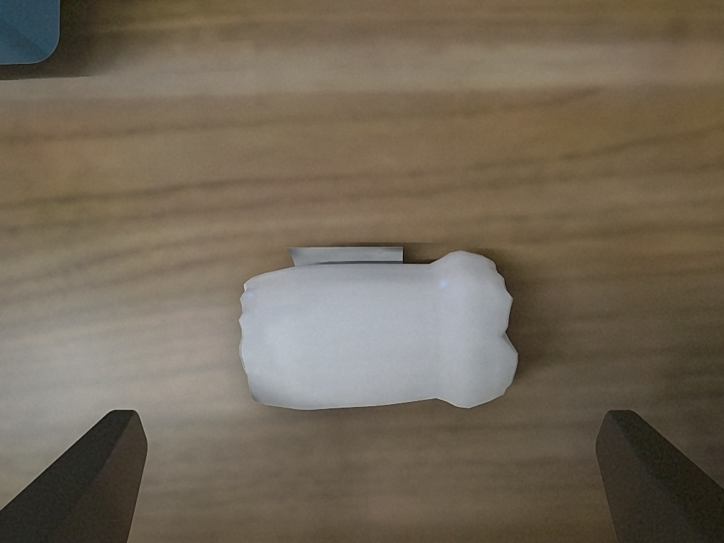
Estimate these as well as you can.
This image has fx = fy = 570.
Point (22,412) nearer to the lens than the small white cylinder seen at (446,343)?
a) Yes
b) No
b) No

Find the distance between point (138,427) and the camera.
a) 17.5 centimetres
b) 9.6 centimetres
b) 9.6 centimetres

how far away is point (262,509) from the camera in this shot
a) 14.1 centimetres
b) 4.1 centimetres
c) 9.3 centimetres
d) 6.2 centimetres
a) 14.1 centimetres

